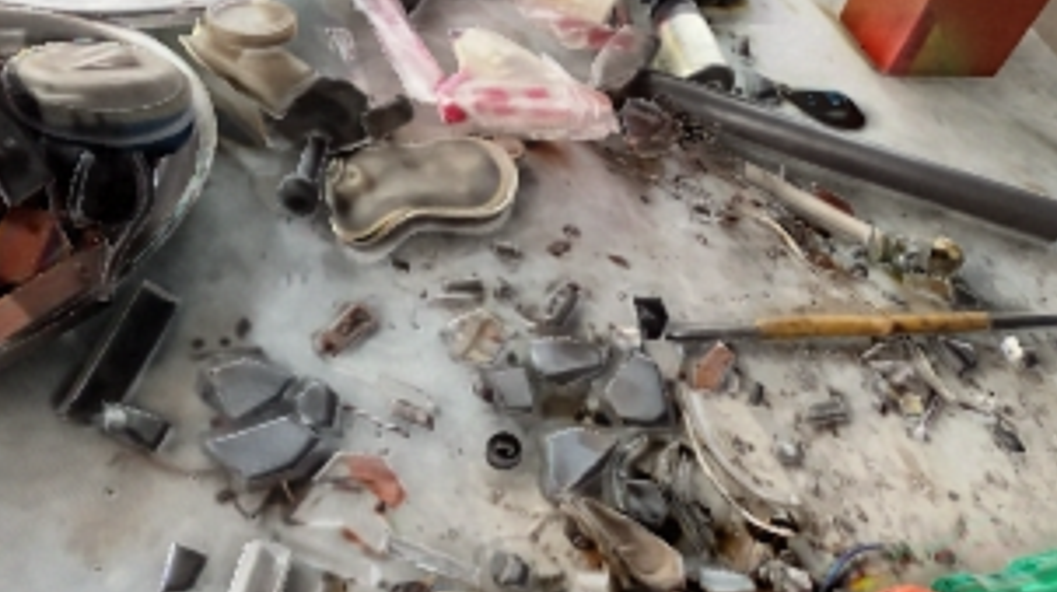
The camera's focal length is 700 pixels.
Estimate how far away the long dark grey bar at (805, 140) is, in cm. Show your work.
Physical span ~ 25.2 cm
Edges: (595, 56), (1056, 241)
Span in the image = sqrt((1056 - 595)**2 + (241 - 56)**2) = 497 px
Distance from the camera = focal length * physical span / span in the image = 700 * 25.2 / 497 = 35.5 cm
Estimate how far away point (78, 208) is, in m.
0.25
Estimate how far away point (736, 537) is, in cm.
25.0
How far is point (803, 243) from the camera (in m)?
0.34
